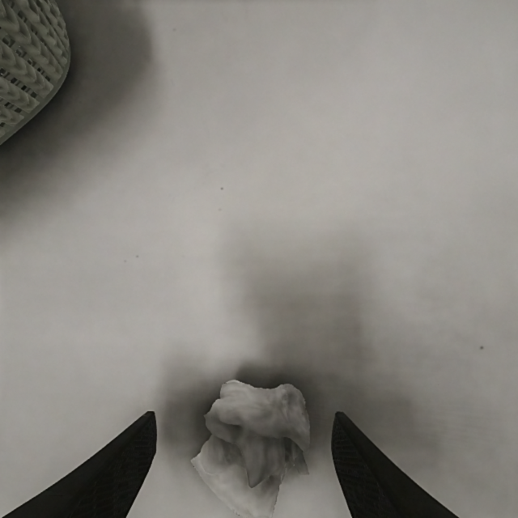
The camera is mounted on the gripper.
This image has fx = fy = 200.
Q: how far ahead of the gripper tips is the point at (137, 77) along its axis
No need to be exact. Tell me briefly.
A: About 1 cm along the axis.
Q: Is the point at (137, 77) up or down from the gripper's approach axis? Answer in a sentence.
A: The gripper should go up.
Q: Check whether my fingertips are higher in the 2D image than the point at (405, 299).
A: No.
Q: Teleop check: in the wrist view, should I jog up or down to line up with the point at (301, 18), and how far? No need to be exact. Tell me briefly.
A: A correction of 21 cm up.
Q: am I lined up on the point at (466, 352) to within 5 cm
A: no
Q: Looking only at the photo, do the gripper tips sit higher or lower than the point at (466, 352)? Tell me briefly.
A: In the photo, the gripper tips appear lower than the point at (466, 352).
